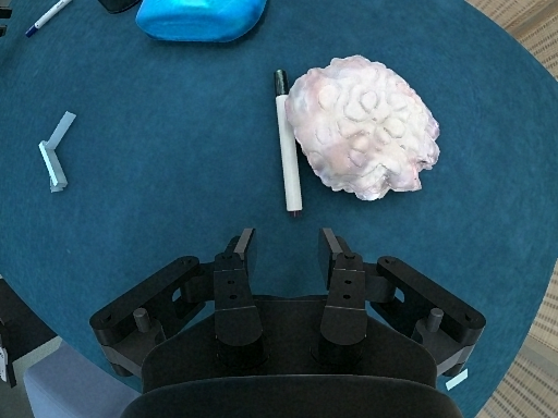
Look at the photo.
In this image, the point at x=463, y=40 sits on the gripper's right.
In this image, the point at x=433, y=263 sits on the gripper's right.
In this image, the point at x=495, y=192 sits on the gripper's right.
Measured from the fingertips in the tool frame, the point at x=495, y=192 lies 253 mm to the right, 20 mm up and 92 mm forward.
